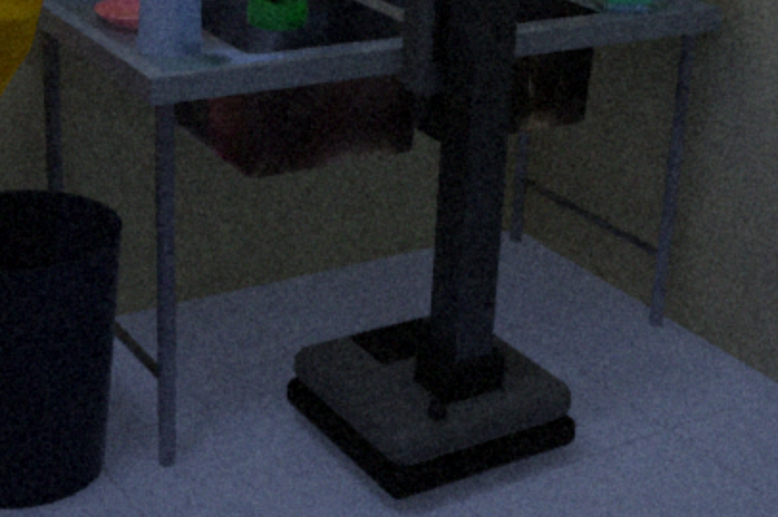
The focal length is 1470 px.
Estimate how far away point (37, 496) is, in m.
3.001
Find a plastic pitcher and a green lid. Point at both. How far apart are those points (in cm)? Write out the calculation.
Plastic pitcher: at (175, 20), depth ~ 300.2 cm
Green lid: at (261, 18), depth ~ 304.1 cm
Offset in the image plane ~ 17.1 cm
Depth offset = 304.1 - 300.2 = 3.9 cm
Straight-line distance = sqrt(offset in the image plane**2 + depth offset**2) = sqrt(17.1**2 + 3.9**2) = 17.5 cm
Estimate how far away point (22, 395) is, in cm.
288.8
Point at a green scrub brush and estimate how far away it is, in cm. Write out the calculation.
Pixel: (642, 0)
Edges: (596, 2), (651, 2)
Apparent size = 651 - 596 = 55 px
Actual size ~ 13.6 cm
Depth = focal length * actual size / apparent size = 1470 * 13.6 / 55 = 363.5 cm
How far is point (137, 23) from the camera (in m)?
3.163
